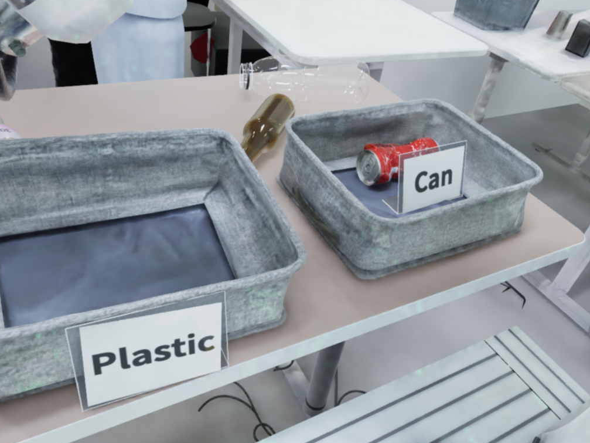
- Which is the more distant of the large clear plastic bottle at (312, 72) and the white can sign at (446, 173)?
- The large clear plastic bottle
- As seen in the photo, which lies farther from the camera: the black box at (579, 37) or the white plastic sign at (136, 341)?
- The black box
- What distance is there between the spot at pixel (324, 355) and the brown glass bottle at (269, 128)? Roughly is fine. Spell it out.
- Sixty-four centimetres
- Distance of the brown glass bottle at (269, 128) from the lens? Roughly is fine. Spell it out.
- Seventy centimetres
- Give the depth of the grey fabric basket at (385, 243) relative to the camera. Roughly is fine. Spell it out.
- Fifty-three centimetres
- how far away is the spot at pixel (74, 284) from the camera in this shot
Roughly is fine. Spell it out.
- Forty-eight centimetres
